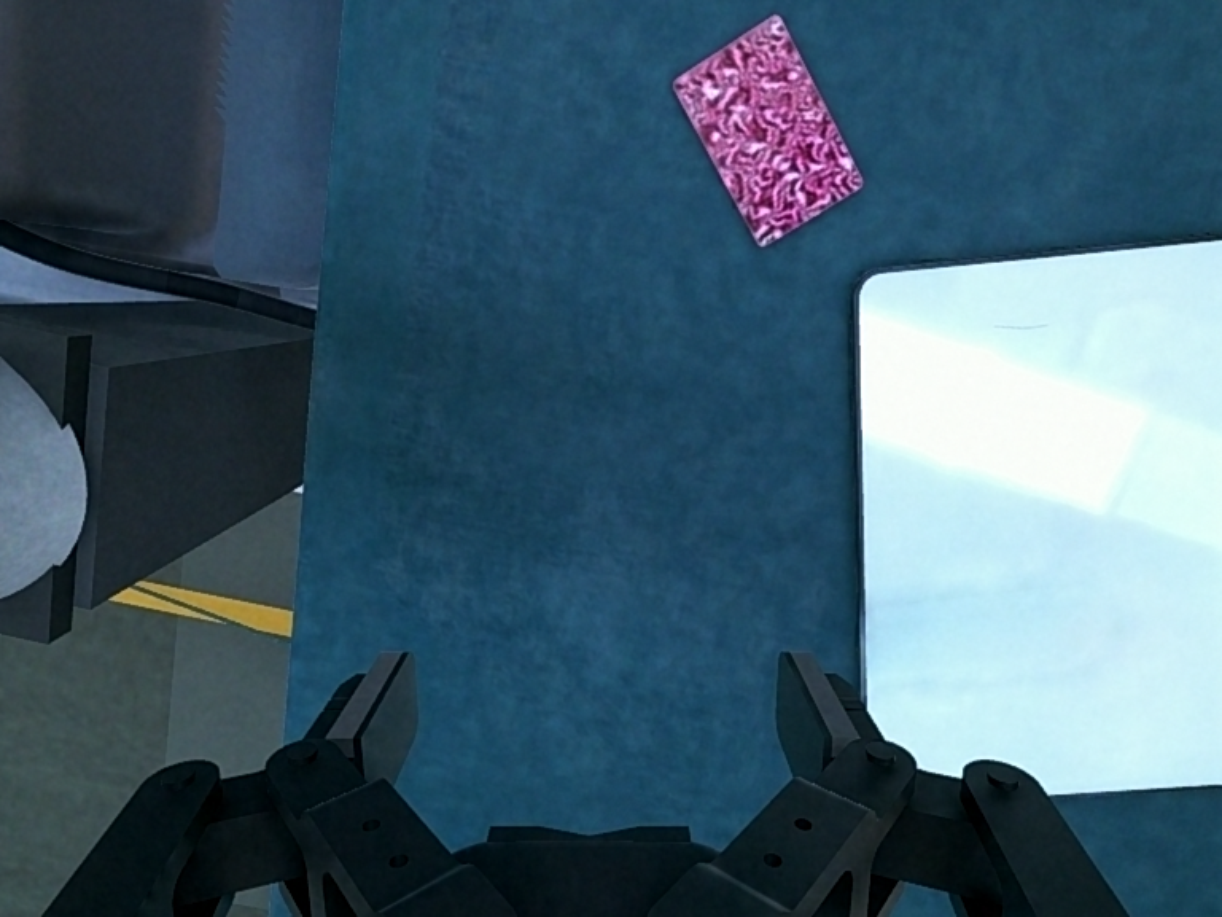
the pink card width, estimated (cm): 5.7
approx. length of the pink card (cm): 8.8
the pink card camera depth (cm): 34.7
